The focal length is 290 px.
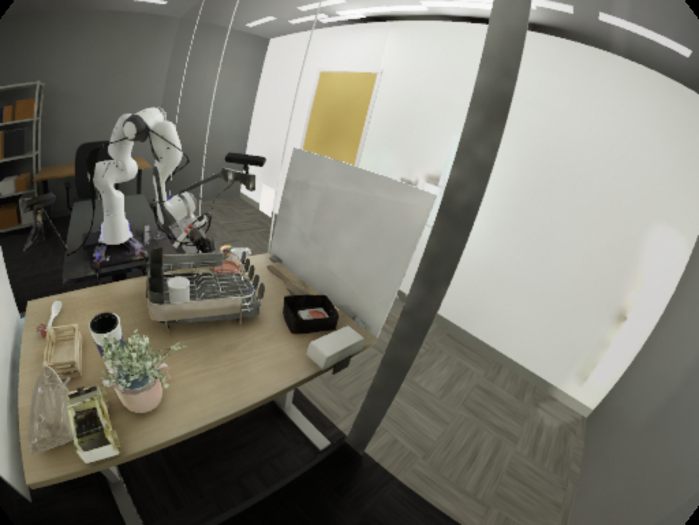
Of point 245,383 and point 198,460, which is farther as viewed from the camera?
point 198,460

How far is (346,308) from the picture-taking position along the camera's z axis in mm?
1166

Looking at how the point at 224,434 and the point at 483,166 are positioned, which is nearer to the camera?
the point at 483,166

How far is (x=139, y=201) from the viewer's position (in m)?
1.78

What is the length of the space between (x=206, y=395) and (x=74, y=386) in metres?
0.39

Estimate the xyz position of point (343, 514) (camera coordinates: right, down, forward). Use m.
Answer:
(-0.028, 1.141, 0.985)

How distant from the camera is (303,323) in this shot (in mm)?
944

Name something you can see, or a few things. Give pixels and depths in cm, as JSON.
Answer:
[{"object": "yellow box", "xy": [94, 416], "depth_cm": 37.3}, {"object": "plastic bag", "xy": [55, 405], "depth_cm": 34.6}, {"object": "green potted plant", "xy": [133, 369], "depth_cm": 47.3}, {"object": "wooden stick", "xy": [294, 289], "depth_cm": 119.3}, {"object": "wooden crate", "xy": [63, 347], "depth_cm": 54.9}, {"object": "dish rack", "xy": [216, 259], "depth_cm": 109.0}]

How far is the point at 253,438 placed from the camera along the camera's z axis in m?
1.25

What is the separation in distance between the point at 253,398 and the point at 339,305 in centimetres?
57.8

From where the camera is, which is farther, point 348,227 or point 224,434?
point 224,434

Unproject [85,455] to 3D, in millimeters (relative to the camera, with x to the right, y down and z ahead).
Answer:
(-535, 391, 324)

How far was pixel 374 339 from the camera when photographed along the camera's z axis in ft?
3.37

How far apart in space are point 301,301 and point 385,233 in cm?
39.5

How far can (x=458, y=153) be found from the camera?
30.42 inches

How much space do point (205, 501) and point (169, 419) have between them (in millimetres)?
769

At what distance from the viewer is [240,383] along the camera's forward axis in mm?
711

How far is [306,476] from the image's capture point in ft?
3.73
